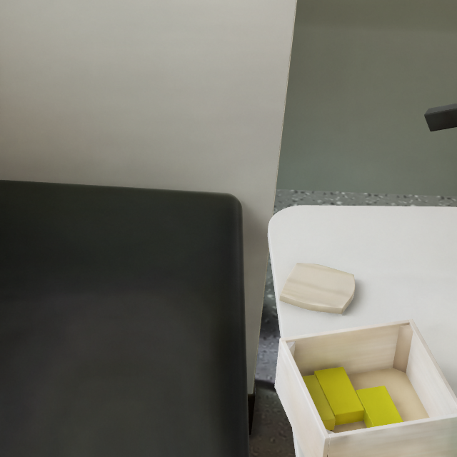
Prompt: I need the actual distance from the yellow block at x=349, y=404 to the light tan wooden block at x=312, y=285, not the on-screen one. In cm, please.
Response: 19

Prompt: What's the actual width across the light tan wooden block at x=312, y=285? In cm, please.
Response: 7

